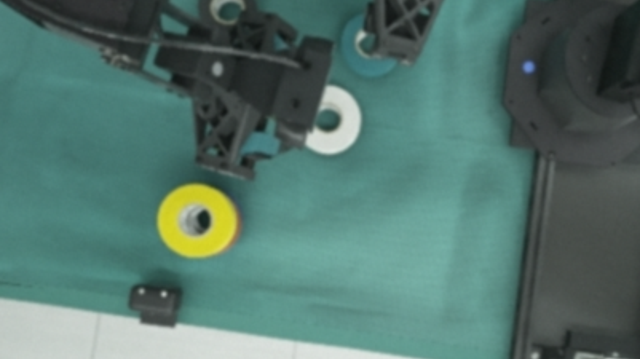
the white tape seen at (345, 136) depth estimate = 595 millimeters
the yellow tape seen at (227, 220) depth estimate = 551 millimeters
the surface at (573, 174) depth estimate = 595 millimeters
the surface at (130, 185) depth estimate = 626 millimeters
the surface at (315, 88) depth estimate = 388 millimeters
